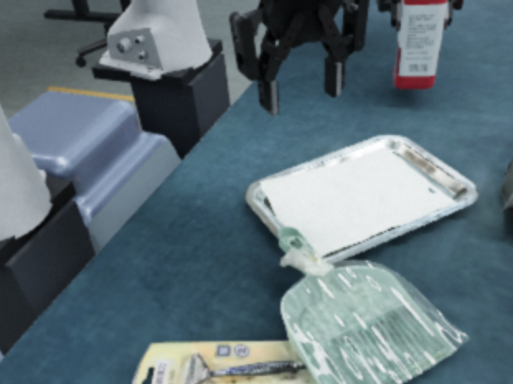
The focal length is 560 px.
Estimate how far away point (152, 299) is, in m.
0.633
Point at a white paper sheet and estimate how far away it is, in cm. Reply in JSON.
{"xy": [338, 220], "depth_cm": 69.5}
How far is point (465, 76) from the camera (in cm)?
94.1
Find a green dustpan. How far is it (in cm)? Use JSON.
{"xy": [358, 309], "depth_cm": 54.5}
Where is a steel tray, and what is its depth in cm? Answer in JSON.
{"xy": [441, 170], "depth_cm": 73.2}
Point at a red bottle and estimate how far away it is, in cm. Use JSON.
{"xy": [419, 20], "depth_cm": 79.1}
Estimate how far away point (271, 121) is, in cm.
90.0
